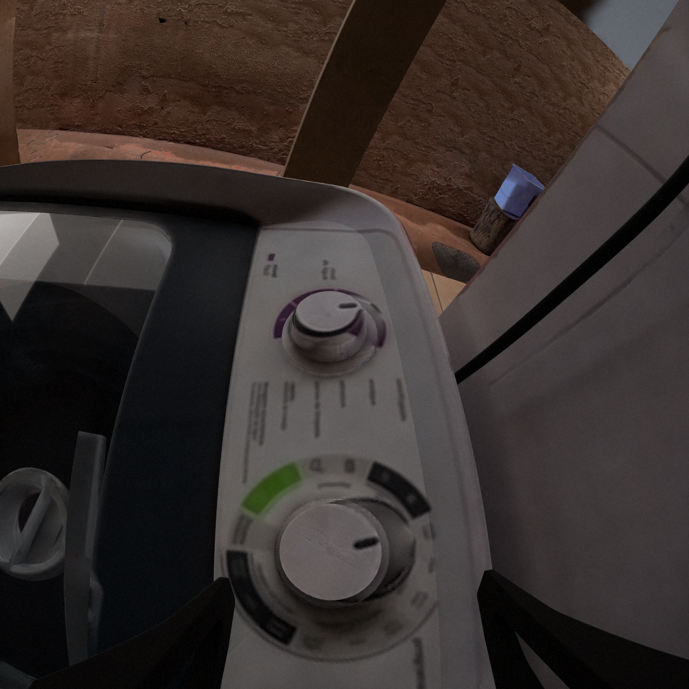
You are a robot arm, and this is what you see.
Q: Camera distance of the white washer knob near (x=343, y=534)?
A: 14.1 centimeters.
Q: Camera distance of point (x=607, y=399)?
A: 17.4 centimeters.
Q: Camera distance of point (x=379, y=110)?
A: 120.0 centimeters.
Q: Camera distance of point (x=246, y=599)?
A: 13.7 centimeters.
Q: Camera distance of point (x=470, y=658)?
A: 11.4 centimeters.
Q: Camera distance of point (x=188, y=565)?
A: 14.4 centimeters.
